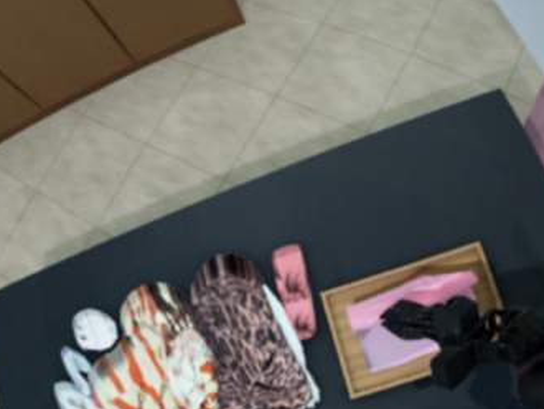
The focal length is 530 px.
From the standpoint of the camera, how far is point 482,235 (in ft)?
3.389

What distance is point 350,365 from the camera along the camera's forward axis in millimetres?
996

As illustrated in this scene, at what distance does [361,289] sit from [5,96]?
1814mm

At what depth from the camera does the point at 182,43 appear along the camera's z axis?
222.9 cm

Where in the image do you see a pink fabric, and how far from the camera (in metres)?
[289,271], 1.073 metres

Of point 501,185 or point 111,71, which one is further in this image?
point 111,71

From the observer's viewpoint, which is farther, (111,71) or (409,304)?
(111,71)

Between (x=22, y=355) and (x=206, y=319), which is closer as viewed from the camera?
(x=206, y=319)

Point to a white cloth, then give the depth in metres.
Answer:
[78,404], 1.069 metres

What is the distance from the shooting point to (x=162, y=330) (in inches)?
42.98

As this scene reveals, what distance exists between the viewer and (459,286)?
92.3 cm

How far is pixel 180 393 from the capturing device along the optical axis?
1.007m

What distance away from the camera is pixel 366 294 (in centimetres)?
103.8

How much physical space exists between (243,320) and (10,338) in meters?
0.634

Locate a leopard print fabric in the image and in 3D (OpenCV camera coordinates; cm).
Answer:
[256,327], at (-3.1, 24.3, 102.6)

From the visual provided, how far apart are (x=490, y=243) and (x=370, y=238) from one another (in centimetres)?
25.3

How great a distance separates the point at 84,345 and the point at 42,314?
16.8 centimetres

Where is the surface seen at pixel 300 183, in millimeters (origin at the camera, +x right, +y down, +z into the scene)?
(63, -45, 1159)

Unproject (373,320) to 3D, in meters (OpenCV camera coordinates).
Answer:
(0.184, 0.208, 0.926)

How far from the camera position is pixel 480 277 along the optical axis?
99.7cm
